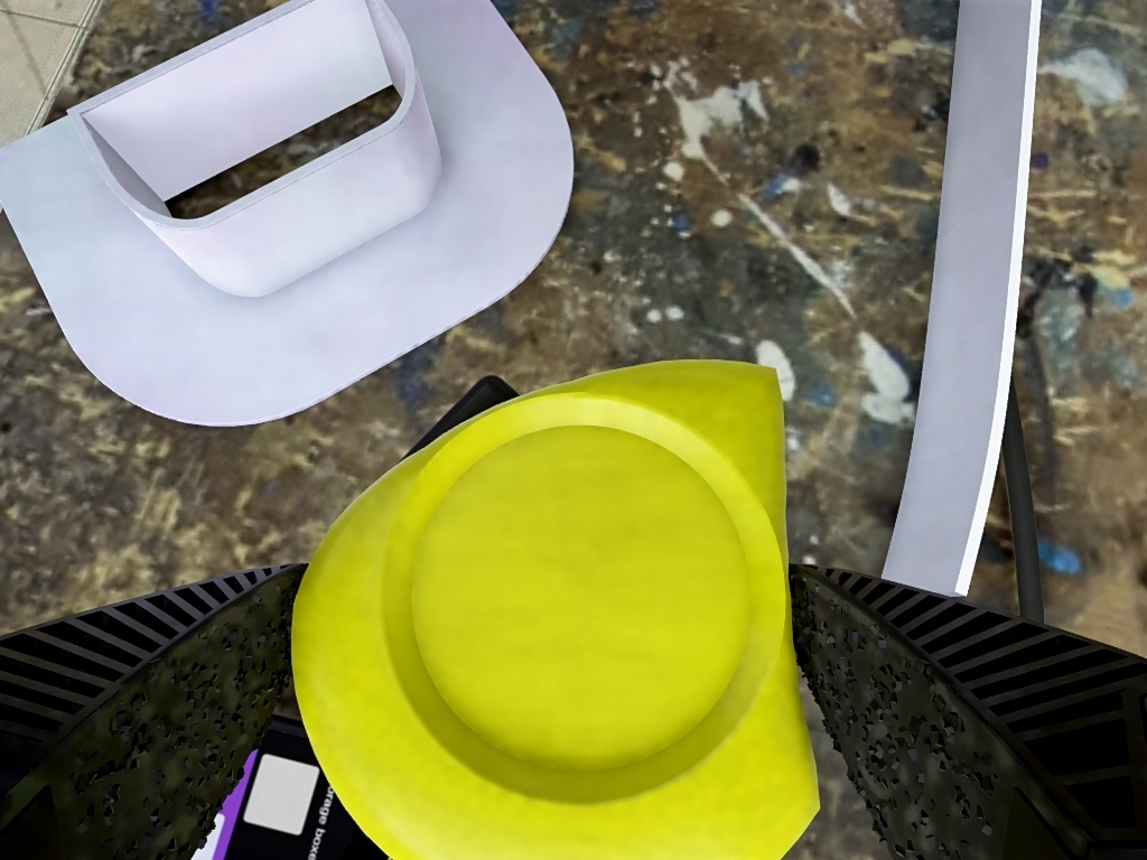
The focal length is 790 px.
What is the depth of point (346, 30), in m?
0.250
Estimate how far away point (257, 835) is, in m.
0.209
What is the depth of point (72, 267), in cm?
26.0
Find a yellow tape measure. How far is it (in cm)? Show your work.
Pixel: (563, 545)
Edge pixels: (291, 646), (790, 604)
Apparent size = sqrt((790 - 291)^2 + (646 - 604)^2) = 501 px
Real size ≈ 6.9 cm
Depth = focal length * real size / apparent size = 790 * 6.9 / 501 = 10.9 cm
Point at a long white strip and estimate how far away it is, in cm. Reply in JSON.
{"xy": [938, 504], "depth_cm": 21.7}
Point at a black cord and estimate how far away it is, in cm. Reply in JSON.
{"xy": [1025, 521], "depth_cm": 22.9}
